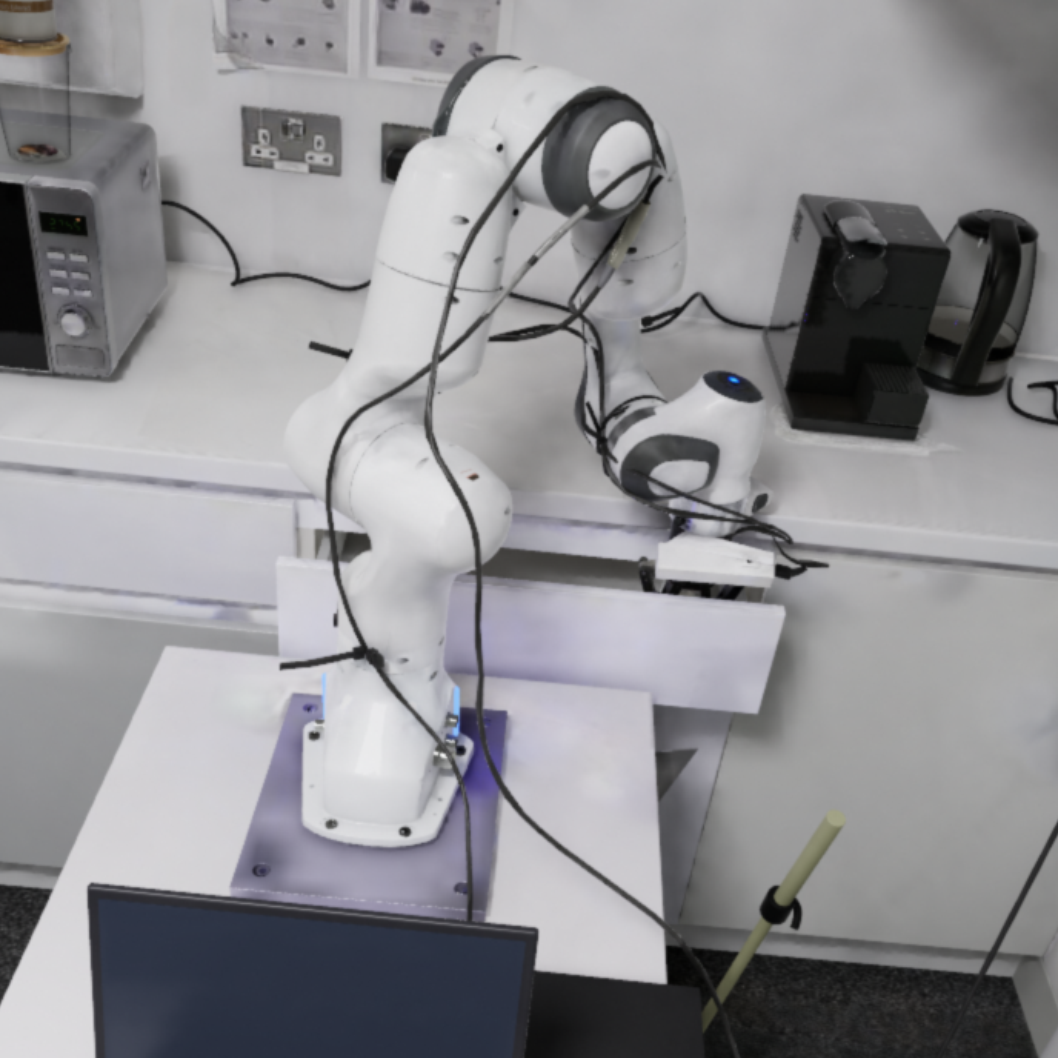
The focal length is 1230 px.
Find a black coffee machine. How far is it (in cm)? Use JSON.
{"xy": [858, 259], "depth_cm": 157.4}
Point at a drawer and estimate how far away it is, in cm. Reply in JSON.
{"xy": [60, 520], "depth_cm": 155.0}
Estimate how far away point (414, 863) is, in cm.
122.7
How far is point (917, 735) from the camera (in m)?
1.722
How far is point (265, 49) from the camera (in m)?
1.735
